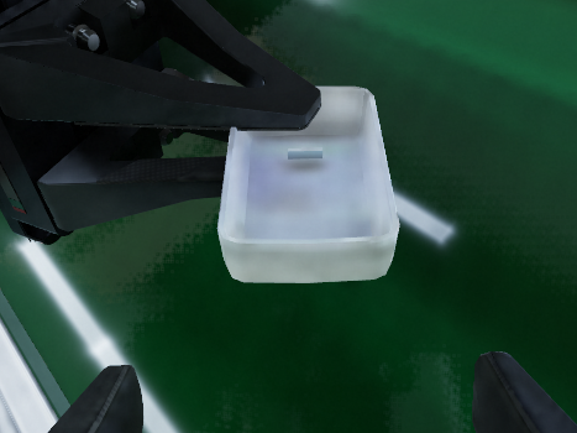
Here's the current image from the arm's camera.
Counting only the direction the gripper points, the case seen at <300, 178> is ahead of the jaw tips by 62 mm.
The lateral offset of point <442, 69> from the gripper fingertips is 84 mm to the right.
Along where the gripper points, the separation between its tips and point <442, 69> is 229 mm.
